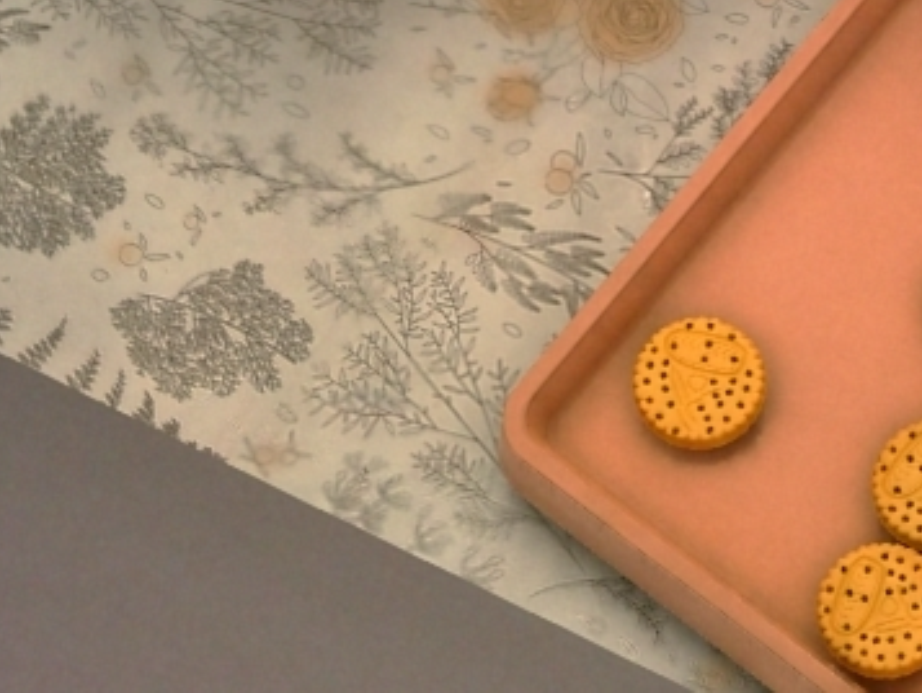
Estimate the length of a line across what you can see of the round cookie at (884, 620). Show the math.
Actual size ≈ 4.9 cm
Opposite edges: (884, 543), (884, 676)
Apparent size = 676 - 543 = 133 px
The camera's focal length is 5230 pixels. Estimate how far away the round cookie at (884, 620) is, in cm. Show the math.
Distance from the camera = focal length × actual size / apparent size = 5230 × 4.9 / 133 = 192.7 cm
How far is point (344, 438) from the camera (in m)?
1.960
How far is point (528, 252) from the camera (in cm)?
198.3
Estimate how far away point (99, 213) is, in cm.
199.2
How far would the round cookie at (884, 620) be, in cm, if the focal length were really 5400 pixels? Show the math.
Distance from the camera = focal length × actual size / apparent size = 5400 × 4.9 / 133 = 198.9 cm
